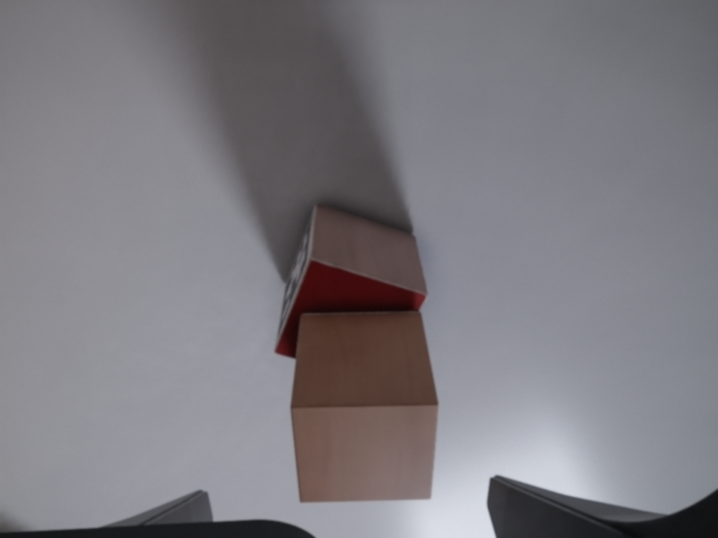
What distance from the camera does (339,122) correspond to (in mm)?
198

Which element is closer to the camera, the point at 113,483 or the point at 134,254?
the point at 134,254

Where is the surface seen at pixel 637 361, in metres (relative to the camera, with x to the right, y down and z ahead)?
(0.123, 0.041, 0.255)

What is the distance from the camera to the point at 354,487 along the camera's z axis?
165 mm

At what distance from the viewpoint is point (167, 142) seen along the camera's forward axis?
20.0 centimetres

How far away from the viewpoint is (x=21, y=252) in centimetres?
22.2

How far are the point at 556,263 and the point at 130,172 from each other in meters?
0.165

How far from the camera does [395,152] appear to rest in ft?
0.669

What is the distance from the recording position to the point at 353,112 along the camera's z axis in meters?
0.196

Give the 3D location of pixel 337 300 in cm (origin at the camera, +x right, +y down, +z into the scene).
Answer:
(-0.7, 1.0, 18.5)

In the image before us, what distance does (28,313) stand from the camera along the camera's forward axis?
0.775ft

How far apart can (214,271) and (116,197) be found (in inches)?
1.76

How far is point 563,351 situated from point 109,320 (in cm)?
19.4

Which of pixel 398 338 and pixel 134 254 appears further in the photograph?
pixel 134 254

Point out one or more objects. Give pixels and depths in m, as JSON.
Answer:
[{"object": "wooden cube", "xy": [348, 385], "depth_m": 0.155}]

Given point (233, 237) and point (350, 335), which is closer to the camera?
point (350, 335)

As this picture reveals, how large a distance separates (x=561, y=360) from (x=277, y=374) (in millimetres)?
126

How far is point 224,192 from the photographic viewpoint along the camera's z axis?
0.210m
